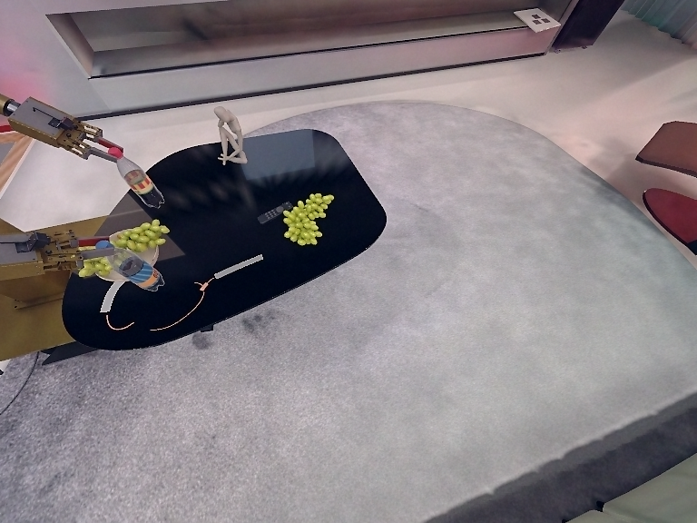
depth from camera for the point at column 77, row 396
Measure in cm. Format: JSON

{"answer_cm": 109.5}

Is the red cap cola bottle at column 130, row 173 in front of the blue cap cola bottle at column 122, row 261, as seen from the camera? Format: JSON

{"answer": false}

From where this photo was taken, how far away is the point at column 68, row 350 (cm)? Format: JSON

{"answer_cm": 103.1}

When you look at this photo, can you tell me which of the two, the point at column 629, row 375 or the point at column 175, row 125, is positioned farther away from the camera that took it? Format: JSON

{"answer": "point at column 175, row 125"}

The beige figurine at column 235, row 127 is how far from the blue cap cola bottle at column 122, row 261 (cm)? Format: JSON

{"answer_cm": 63.0}

